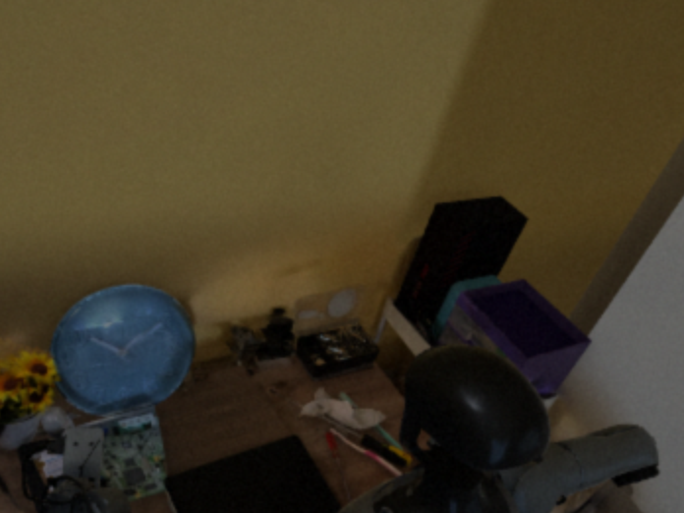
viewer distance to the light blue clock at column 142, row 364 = 111 cm
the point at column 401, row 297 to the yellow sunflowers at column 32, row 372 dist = 77 cm
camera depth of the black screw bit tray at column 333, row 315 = 137 cm
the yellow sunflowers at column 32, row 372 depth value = 95 cm
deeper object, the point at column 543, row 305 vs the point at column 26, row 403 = The point at column 543, row 305
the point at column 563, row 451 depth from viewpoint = 81 cm
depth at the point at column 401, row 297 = 141 cm
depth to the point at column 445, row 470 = 66 cm
